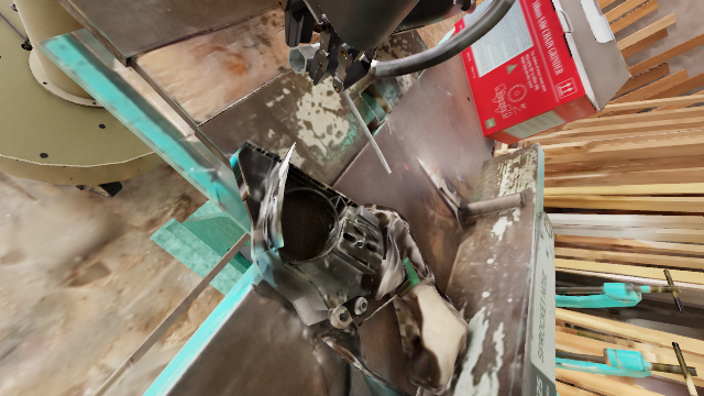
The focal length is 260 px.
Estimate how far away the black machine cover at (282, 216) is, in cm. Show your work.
True size ≈ 19.6 cm
Opposite edges: (233, 170), (367, 294)
Apparent size = √((367 − 233)² + (294 − 170)²) = 183 px
Distance = focal length × true size / apparent size = 260 × 19.6 / 183 = 27.8 cm
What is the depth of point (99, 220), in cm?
86.8
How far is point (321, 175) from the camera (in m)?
0.338
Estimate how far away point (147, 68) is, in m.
0.240
